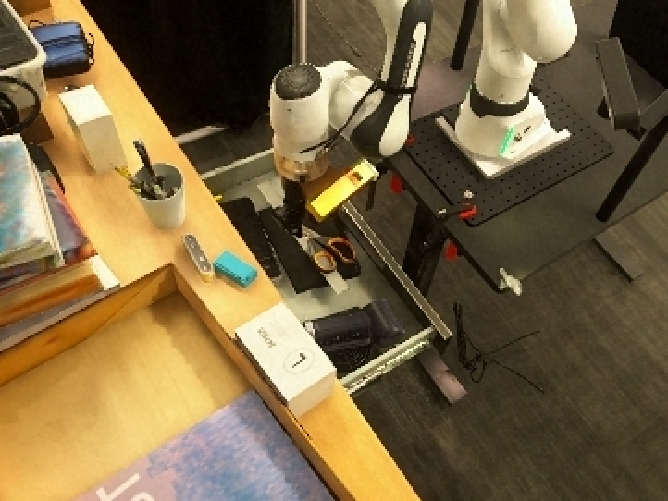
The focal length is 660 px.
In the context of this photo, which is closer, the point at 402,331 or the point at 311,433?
the point at 311,433

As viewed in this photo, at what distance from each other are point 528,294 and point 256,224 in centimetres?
125.0

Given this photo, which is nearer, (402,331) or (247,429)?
(247,429)

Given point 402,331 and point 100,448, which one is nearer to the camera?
point 100,448

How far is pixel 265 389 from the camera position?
3.072ft

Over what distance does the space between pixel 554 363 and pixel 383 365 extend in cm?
114.0

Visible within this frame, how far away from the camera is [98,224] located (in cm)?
115.3

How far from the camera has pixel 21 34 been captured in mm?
1190

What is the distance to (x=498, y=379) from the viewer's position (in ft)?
6.727

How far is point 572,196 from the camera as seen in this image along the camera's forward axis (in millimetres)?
1435

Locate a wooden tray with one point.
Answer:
[78,374]

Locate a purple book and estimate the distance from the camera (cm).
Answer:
(210, 483), 90.5 cm

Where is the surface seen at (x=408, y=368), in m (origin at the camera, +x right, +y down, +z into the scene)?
(0.239, 0.378, 2.062)

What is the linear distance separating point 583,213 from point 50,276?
3.428 ft

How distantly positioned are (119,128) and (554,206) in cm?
89.0

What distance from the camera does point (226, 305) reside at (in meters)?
1.078

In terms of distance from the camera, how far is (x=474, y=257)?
4.362 feet

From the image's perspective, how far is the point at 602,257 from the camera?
7.668ft

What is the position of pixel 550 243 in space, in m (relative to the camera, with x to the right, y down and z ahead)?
(0.466, -0.017, 1.360)

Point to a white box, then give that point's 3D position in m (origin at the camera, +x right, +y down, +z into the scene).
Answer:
(82,100), at (-0.391, -0.235, 1.133)
